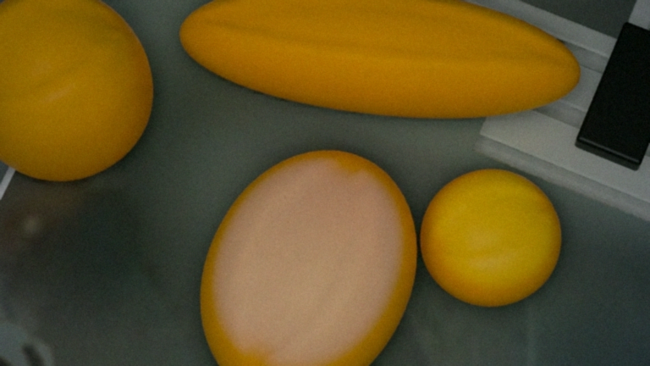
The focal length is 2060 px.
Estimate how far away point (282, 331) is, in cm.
88.6
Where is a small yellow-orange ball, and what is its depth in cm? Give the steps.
Location: (471, 240)
Opposite edges: (420, 238), (561, 238)
Apparent size = 561 - 420 = 141 px
True size ≈ 6.3 cm
Distance from the camera = focal length * true size / apparent size = 2060 * 6.3 / 141 = 92.0 cm
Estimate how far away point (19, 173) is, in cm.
94.9
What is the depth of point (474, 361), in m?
0.920
